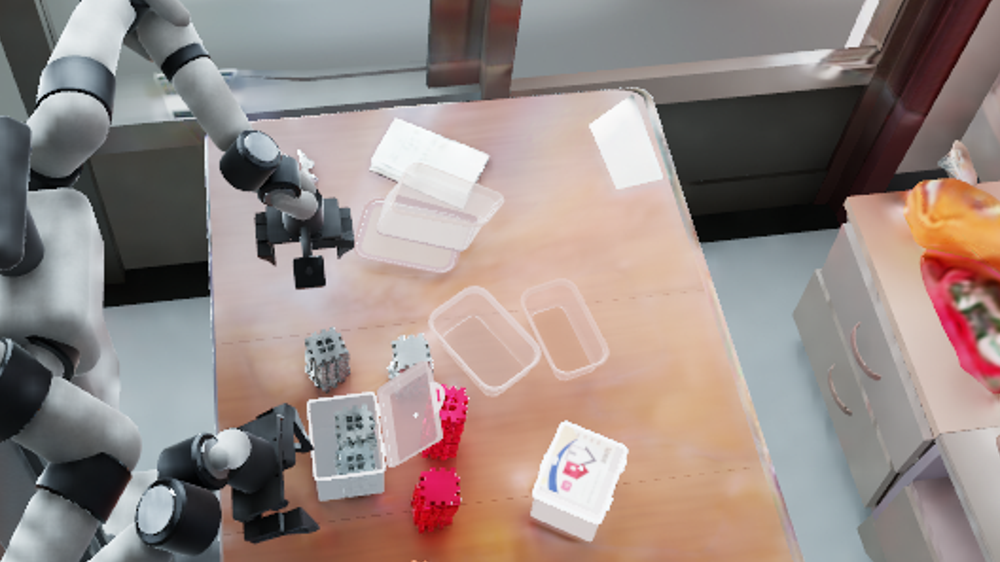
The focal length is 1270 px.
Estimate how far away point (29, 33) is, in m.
2.235
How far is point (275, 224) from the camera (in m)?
1.761
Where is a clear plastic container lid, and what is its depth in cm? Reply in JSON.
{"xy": [366, 241], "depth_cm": 209.6}
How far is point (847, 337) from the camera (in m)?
2.521
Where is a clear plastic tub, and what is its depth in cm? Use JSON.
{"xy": [563, 351], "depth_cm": 197.7}
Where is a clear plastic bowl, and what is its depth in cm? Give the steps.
Pixel: (478, 352)
Edges: (448, 299), (520, 379)
Size in pixels = √((520 − 448)² + (379 − 299)²) = 108 px
Physical size ≈ 17.2 cm
Distance = focal length × physical size / size in pixels = 1270 × 17.2 / 108 = 202.3 cm
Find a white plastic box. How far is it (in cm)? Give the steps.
Pixel: (565, 494)
Edges: (557, 527), (597, 433)
Size in pixels = √((597 − 557)² + (527 − 433)²) = 102 px
Physical size ≈ 14.3 cm
Distance = focal length × physical size / size in pixels = 1270 × 14.3 / 102 = 178.0 cm
